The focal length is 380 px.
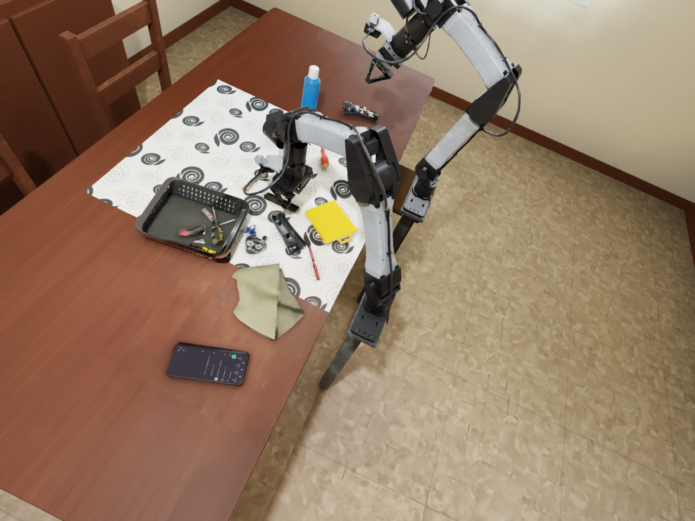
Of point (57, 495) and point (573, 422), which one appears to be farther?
point (573, 422)

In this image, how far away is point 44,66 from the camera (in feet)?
4.76

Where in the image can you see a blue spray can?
[310,100]

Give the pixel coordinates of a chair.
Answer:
[96, 35]

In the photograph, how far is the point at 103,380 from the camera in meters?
0.79

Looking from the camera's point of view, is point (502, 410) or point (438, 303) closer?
point (502, 410)

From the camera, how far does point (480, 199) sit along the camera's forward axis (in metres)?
2.54

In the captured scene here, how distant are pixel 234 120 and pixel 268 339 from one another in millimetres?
769

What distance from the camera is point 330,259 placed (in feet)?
3.48

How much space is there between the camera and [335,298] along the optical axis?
99.9 centimetres

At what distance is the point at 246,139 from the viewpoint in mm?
1232

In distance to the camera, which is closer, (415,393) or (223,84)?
(223,84)

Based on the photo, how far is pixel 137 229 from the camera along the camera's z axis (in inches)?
36.21

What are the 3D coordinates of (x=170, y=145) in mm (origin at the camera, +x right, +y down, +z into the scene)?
(-536, -347, 1151)

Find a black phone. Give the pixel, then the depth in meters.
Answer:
(203,364), 0.832 meters

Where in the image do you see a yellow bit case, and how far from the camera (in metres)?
[335,228], 1.102 metres

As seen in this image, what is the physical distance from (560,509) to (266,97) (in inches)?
80.68

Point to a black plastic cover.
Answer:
(279, 218)

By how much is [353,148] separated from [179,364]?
22.90 inches

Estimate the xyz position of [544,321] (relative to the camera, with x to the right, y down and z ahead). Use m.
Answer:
(1.099, 0.338, 2.126)

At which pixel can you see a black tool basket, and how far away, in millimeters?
(184, 213), 1028 millimeters

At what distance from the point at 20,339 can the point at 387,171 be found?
2.726 feet

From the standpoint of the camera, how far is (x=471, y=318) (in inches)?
79.97
